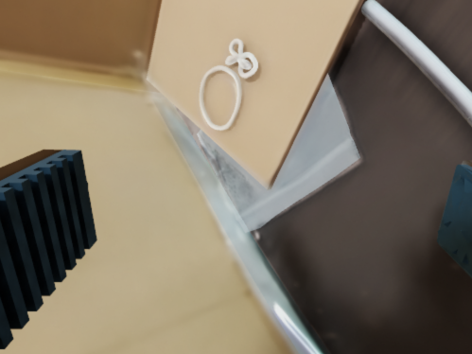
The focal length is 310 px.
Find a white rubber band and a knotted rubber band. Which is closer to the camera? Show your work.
White rubber band: pixel (206, 116), depth ≈ 23.1 cm
Knotted rubber band: pixel (229, 59), depth ≈ 20.6 cm
Comparison: 20.6 < 23.1
Closer to the camera: knotted rubber band
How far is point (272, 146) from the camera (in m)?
0.191
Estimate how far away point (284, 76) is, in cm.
18.0
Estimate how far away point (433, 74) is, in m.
0.127
